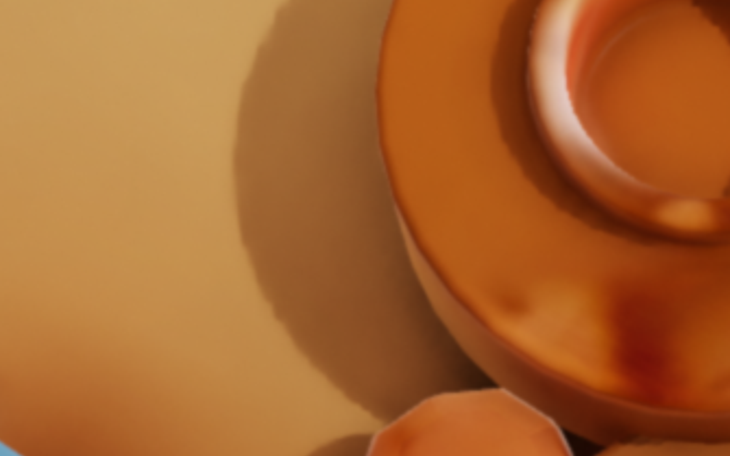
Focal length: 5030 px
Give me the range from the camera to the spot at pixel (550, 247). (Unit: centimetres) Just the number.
111.9

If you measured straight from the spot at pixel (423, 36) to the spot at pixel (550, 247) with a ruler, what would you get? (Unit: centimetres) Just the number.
6.1

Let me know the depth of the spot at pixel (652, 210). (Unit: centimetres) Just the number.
110.6

